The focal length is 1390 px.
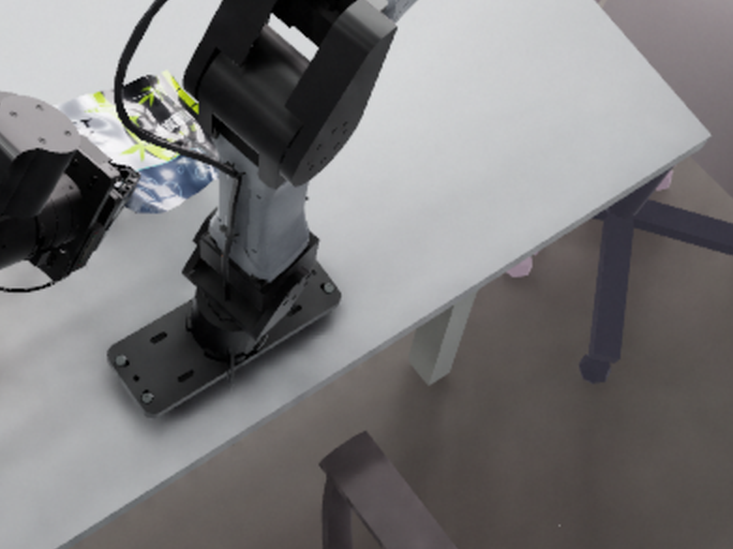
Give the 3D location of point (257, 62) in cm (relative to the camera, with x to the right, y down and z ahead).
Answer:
(-6.3, -12.2, 80.3)

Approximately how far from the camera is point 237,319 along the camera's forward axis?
3.561ft

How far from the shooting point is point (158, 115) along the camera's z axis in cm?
116.2

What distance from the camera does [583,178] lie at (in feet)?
4.316

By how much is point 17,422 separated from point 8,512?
74 mm

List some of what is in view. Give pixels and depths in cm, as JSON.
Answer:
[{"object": "chair", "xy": [392, 519], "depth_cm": 127.6}]

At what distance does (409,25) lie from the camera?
135.3 centimetres

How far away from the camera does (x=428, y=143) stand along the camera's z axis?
130.0cm

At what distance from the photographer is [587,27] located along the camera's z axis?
4.571ft

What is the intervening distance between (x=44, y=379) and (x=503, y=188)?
455 millimetres

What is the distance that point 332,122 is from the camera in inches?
31.29

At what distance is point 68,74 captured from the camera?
1.258 metres

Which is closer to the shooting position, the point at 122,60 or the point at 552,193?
the point at 122,60

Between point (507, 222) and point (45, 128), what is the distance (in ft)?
1.685

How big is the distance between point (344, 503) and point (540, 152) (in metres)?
0.393

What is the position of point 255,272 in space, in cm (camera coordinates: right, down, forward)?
(-8.1, -0.1, 101.7)

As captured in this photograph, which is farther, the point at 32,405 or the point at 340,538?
the point at 340,538

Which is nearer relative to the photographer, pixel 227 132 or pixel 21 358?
pixel 227 132
